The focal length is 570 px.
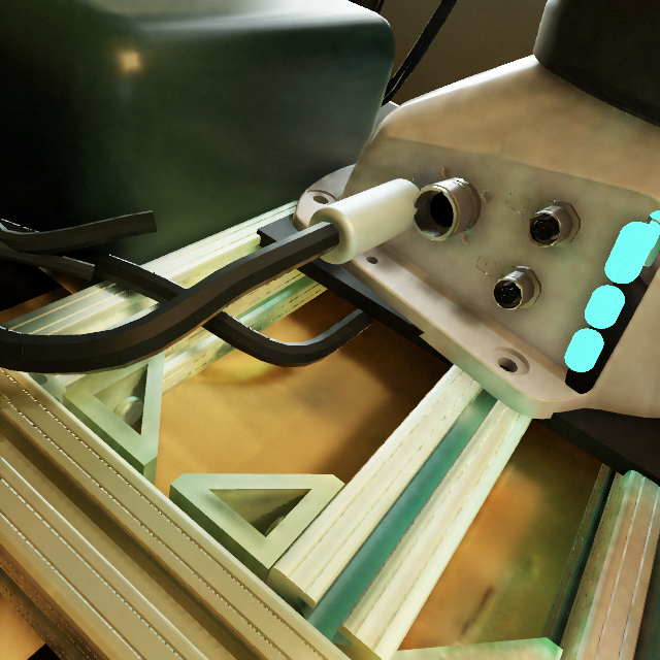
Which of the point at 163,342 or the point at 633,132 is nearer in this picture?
the point at 163,342

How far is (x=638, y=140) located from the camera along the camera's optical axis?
0.638 feet

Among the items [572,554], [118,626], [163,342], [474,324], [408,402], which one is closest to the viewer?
[118,626]

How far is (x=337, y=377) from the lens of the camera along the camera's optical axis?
0.884ft

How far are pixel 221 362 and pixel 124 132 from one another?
0.105 meters

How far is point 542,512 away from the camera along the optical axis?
0.782ft

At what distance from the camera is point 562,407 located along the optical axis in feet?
0.737

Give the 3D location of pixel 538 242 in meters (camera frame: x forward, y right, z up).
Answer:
(0.210, 0.077, 0.032)

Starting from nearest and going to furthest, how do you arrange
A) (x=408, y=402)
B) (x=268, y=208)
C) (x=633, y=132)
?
(x=633, y=132) < (x=408, y=402) < (x=268, y=208)

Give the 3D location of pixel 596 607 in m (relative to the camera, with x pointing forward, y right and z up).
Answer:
(0.167, 0.078, -0.082)

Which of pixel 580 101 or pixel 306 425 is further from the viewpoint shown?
pixel 306 425

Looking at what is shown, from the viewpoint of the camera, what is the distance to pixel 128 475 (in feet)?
0.533

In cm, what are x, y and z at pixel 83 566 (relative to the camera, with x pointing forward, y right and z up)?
(14.1, -6.1, -5.9)

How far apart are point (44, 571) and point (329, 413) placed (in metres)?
0.134

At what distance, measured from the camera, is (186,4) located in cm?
22.8

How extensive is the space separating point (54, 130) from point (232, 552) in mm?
157

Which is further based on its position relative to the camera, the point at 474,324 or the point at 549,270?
the point at 474,324

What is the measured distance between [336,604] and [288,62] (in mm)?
214

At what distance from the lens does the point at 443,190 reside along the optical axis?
22.2cm

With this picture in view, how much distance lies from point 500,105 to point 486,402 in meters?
0.121

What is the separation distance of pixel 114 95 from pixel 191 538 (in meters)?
0.143

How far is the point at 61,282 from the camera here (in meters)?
0.249

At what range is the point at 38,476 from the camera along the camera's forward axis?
16.8 centimetres
